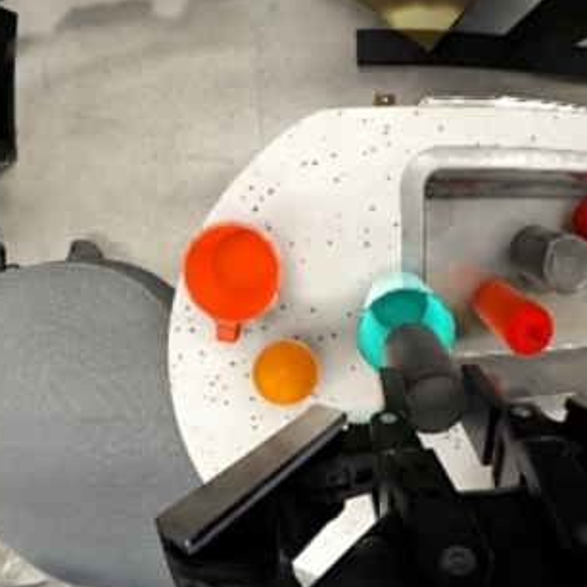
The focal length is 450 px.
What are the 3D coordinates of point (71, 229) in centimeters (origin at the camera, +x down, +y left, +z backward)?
(-13.7, 47.5, -88.7)

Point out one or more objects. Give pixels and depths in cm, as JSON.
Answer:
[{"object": "orange ball", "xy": [290, 363], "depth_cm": 26.0}, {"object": "red-orange cup", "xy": [229, 252], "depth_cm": 28.2}, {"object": "red ketchup bottle", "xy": [501, 309], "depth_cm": 27.5}]

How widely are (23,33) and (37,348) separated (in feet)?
2.699

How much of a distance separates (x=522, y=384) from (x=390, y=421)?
0.239 metres

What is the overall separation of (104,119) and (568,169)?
33.56 inches

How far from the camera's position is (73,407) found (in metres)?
0.429

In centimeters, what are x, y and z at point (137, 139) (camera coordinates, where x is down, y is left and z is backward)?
(-30.3, 31.3, -82.8)

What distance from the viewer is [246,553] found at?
0.073 metres

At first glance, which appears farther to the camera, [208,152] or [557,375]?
[208,152]

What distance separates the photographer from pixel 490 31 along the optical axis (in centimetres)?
70.3

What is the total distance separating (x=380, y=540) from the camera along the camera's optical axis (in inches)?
2.96

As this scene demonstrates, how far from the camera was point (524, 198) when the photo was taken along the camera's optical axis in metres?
0.316

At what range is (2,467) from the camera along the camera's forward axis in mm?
472

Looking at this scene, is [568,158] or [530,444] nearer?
[530,444]

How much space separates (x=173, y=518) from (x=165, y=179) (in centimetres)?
84.2

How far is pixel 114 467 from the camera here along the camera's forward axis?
1.446 ft

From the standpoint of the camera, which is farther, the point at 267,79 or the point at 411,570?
the point at 267,79

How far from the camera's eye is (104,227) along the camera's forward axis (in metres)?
0.878
